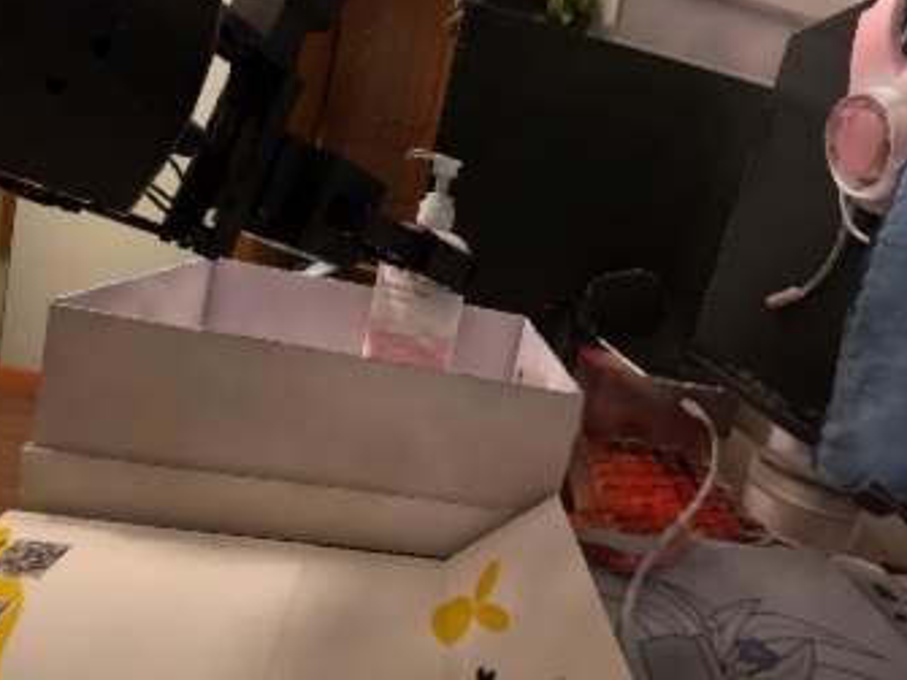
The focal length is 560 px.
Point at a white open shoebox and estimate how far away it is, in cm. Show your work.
Position in the image: (326, 413)
Endpoints: (43, 342), (578, 412)
Size in the image = sqrt((578 - 43)^2 + (412 - 342)^2) = 540 px
True size: about 26.8 cm
Depth = focal length * true size / size in the image = 560 * 26.8 / 540 = 27.8 cm
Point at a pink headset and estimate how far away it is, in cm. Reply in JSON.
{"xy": [856, 161], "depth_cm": 33.5}
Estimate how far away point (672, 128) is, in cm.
57.6
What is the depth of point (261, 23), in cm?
26.1
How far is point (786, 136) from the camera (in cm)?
50.2
